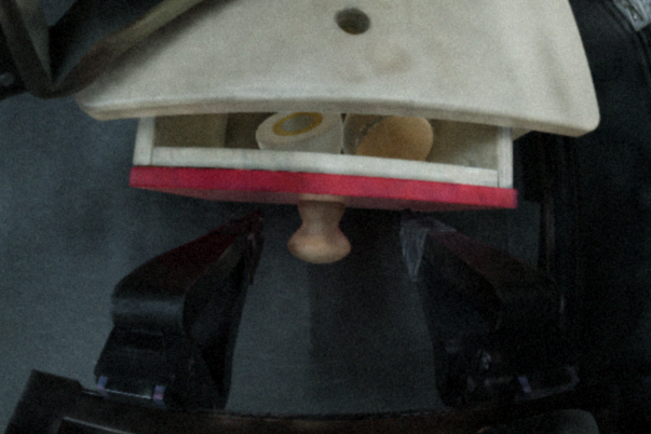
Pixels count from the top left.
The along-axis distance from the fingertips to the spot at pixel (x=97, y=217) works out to 0.027 metres.
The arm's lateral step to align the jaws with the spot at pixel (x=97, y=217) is 0.132 metres to the left.
